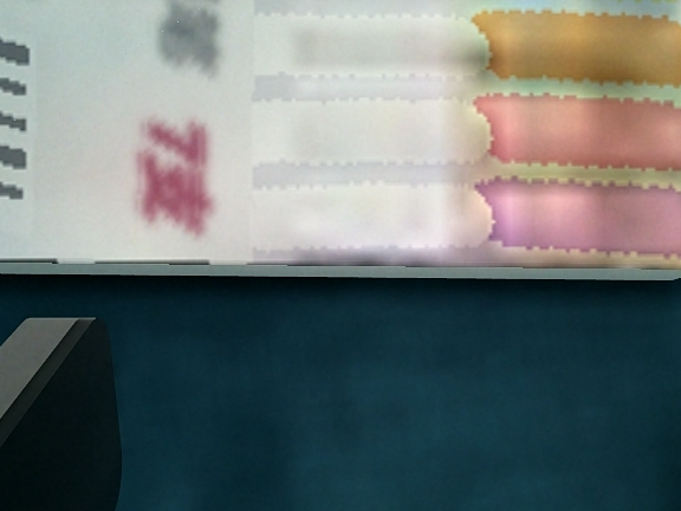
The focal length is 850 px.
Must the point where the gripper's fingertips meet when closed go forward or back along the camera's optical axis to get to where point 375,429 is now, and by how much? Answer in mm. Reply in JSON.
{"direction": "forward", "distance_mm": 51}

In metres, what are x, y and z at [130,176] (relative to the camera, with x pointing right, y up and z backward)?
(-0.031, 0.012, -0.126)

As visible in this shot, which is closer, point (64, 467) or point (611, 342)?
point (64, 467)

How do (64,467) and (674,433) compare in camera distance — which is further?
(674,433)

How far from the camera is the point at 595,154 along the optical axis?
12.6 cm

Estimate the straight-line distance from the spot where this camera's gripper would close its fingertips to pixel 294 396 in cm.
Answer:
5.4

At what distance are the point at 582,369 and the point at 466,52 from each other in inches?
2.17

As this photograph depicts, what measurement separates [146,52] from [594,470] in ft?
0.319

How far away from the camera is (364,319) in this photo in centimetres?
14.0

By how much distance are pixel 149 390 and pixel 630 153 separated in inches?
3.34

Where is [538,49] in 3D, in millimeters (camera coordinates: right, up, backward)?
(30, 31, -126)

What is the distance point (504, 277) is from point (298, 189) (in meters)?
0.037

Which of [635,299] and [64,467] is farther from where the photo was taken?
[635,299]

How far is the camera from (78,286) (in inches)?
5.53

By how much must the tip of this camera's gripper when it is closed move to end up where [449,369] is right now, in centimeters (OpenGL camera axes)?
(1.0, -0.3, -5.1)

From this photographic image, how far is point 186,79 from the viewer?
0.415ft

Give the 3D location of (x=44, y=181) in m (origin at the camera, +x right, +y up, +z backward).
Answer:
(-0.044, 0.011, -0.126)

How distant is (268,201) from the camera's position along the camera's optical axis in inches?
4.96

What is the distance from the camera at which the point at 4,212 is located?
0.126 meters

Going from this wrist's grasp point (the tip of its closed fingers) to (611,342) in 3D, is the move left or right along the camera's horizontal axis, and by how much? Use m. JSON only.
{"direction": "right", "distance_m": 0.037}

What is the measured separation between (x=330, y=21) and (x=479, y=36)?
22 mm

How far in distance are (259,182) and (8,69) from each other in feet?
0.134

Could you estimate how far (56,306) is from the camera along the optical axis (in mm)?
140

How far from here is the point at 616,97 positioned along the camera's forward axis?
4.97 inches

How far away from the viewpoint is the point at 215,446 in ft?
0.458
